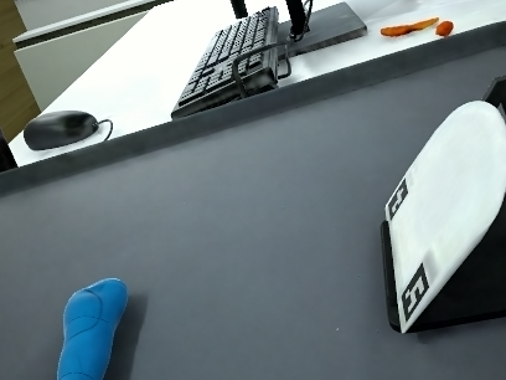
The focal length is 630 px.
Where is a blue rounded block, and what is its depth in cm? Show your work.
Pixel: (99, 299)
Opposite edges: (66, 307), (126, 304)
Size in pixels = sqrt((126 - 66)^2 + (307 - 304)^2) = 60 px
Physical size: about 3.3 cm
Distance from the camera = focal length * physical size / size in pixels = 630 * 3.3 / 60 = 34.6 cm
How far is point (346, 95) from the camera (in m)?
0.627
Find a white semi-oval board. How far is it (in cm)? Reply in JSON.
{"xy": [469, 195], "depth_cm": 27.0}
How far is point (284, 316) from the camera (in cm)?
32.3
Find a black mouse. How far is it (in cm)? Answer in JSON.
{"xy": [68, 128], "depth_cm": 79.1}
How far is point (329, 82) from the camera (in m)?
0.633
